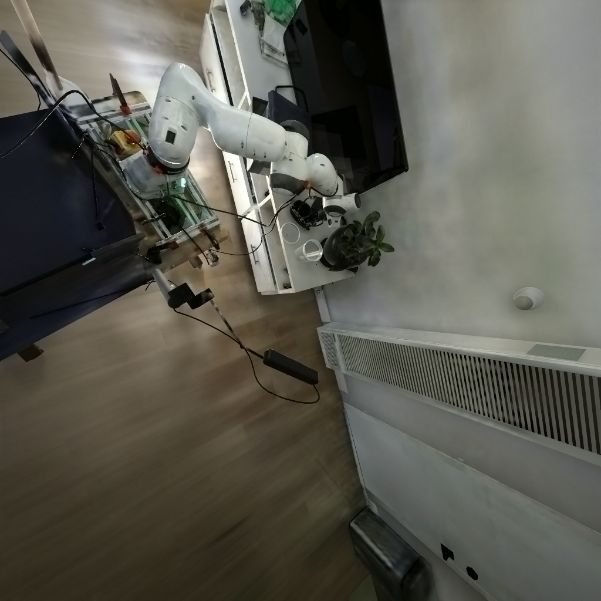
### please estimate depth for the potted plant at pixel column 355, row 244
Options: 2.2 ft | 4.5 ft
4.5 ft

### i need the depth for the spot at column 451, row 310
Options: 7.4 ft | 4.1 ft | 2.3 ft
4.1 ft

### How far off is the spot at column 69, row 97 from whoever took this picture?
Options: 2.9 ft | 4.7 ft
2.9 ft

